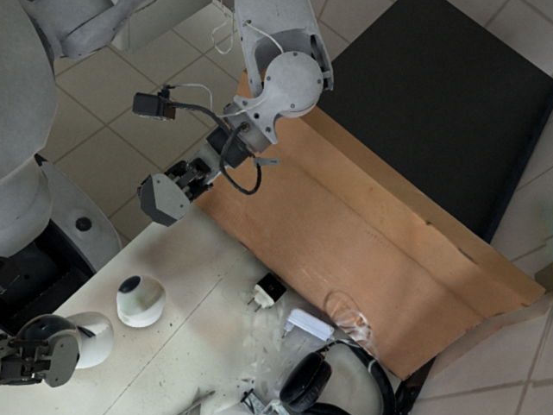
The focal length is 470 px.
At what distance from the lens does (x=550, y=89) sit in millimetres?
1585

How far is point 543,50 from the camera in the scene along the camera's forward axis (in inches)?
69.99

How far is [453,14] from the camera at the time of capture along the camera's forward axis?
1.634m

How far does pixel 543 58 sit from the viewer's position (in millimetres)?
1797

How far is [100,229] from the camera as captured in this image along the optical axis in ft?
5.027

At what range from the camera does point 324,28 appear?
2332mm

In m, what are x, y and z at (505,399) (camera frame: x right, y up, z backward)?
(0.336, -0.280, -0.670)

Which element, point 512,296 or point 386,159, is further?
point 386,159

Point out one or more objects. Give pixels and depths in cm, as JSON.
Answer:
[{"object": "white power adapter", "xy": [313, 324], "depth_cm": 91.0}]

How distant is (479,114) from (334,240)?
843 millimetres

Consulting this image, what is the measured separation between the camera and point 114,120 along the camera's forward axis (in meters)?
2.131

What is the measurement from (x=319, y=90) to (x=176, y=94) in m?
1.839

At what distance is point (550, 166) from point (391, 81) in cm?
50.3

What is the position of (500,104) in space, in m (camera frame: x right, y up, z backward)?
(0.725, 0.332, -1.475)

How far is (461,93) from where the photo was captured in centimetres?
144.8

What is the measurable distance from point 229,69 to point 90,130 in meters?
0.776

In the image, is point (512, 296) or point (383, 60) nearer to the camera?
point (512, 296)

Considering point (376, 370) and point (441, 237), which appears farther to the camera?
point (376, 370)
